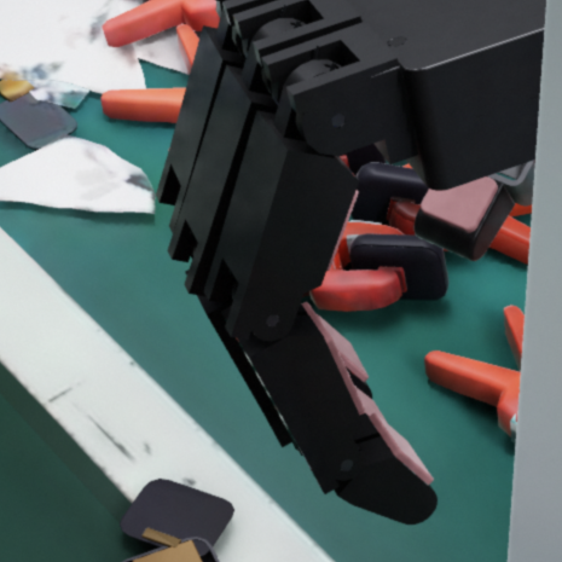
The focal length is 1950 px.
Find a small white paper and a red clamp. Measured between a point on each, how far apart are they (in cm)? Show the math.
Small white paper: pixel (42, 183), depth ≈ 89.3 cm
Red clamp: pixel (151, 103), depth ≈ 91.7 cm
Gap in the image plane ≈ 6.2 cm
Depth gap = 91.7 - 89.3 = 2.4 cm
Distance = √(gap in the image plane² + depth gap²) = √(6.2² + 2.4²) = 6.6 cm
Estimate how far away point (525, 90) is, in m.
0.525
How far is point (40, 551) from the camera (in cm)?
76.9
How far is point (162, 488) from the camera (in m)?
0.781
